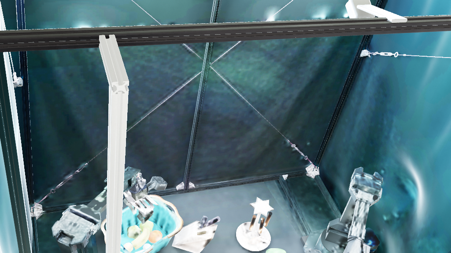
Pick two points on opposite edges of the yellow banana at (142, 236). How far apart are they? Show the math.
Actual size ~ 8.6 cm
Edges: (134, 247), (148, 229)
Size in the image = sqrt((148 - 134)**2 + (247 - 229)**2) = 23 px
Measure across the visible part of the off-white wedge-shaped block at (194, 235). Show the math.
Actual size ~ 11.9 cm
Edges: (189, 251), (199, 221)
Size in the image = sqrt((199 - 189)**2 + (251 - 221)**2) = 32 px
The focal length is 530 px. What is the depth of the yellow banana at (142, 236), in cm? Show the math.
Depth = focal length * actual size / size in the image = 530 * 8.6 / 23 = 198.2 cm
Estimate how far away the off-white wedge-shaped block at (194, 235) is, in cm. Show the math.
Depth = focal length * actual size / size in the image = 530 * 11.9 / 32 = 197.1 cm
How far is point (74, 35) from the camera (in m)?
0.673
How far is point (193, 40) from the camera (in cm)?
73.6
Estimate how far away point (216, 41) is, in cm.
75.0
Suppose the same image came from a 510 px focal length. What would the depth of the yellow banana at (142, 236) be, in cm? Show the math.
Depth = focal length * actual size / size in the image = 510 * 8.6 / 23 = 190.7 cm
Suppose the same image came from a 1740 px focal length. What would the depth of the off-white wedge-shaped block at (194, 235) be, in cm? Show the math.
Depth = focal length * actual size / size in the image = 1740 * 11.9 / 32 = 647.1 cm
